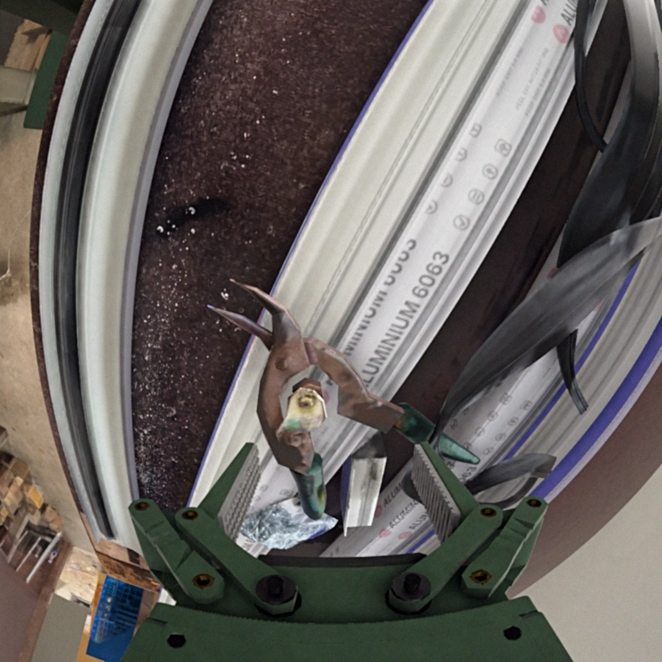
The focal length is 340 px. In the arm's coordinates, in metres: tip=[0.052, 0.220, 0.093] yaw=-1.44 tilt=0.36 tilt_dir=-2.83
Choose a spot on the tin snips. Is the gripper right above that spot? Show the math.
Tin snips: pixel (303, 417)
Going straight down, the gripper lands at: (330, 398)
Offset right in the picture ≈ -0.018 m
Offset up in the picture ≈ 0.015 m (measured in the arm's xy plane; from this camera angle, the point appears below the landing spot)
Picture right, in the arm's axes = (cos(yaw), sin(yaw)) = (cos(-1.44), sin(-1.44)) = (0.130, -0.991)
Picture up, in the arm's axes = (-sin(yaw), cos(yaw)) = (0.991, 0.130)
Move = offset right × picture right + offset up × picture up = -0.018 × (0.130, -0.991) + 0.015 × (0.991, 0.130) = (0.013, 0.020) m
New position = tip + move = (0.052, 0.220) + (0.013, 0.020) = (0.065, 0.240) m
Length of the move = √(0.013² + 0.020²) = 0.024 m
Lined up (within 0.02 m)? 0.024 ≥ 0.02, so no
